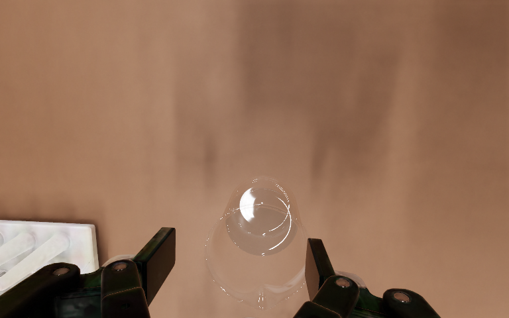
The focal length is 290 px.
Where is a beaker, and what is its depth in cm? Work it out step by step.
Position in the image: (271, 258)
Edges: (232, 298), (294, 196)
Span in pixels = √((294 - 232)² + (298 - 196)²) = 119 px
Real span ≈ 7.2 cm
Depth = focal length × real span / span in pixels = 290 × 7.2 / 119 = 17.5 cm
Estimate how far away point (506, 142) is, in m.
0.202
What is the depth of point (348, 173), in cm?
21.3
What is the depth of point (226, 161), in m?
0.217
